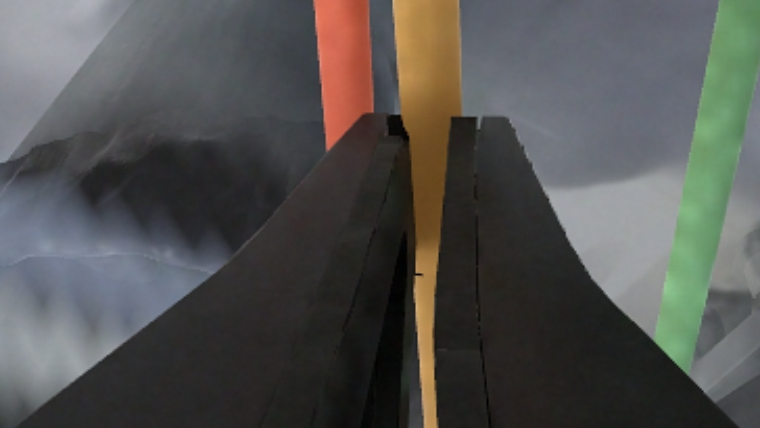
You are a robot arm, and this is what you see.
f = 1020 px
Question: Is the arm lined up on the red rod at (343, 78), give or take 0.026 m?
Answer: Yes

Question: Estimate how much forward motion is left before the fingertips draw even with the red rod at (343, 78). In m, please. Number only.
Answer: 0.013

